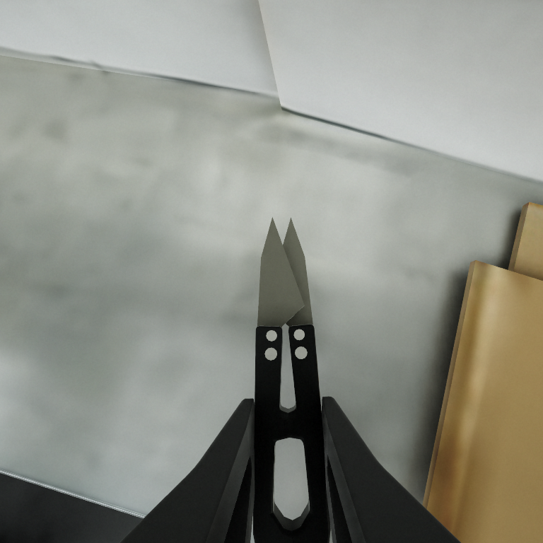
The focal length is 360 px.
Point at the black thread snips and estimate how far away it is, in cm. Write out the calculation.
Location: (287, 291)
Edges: (255, 380), (318, 380)
Size in the image = 318 - 255 = 63 px
Real size ≈ 1.8 cm
Depth = focal length · real size / size in the image = 360 · 1.8 / 63 = 10.3 cm
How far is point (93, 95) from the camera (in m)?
0.202
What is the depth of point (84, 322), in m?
0.179
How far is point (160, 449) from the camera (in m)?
0.168
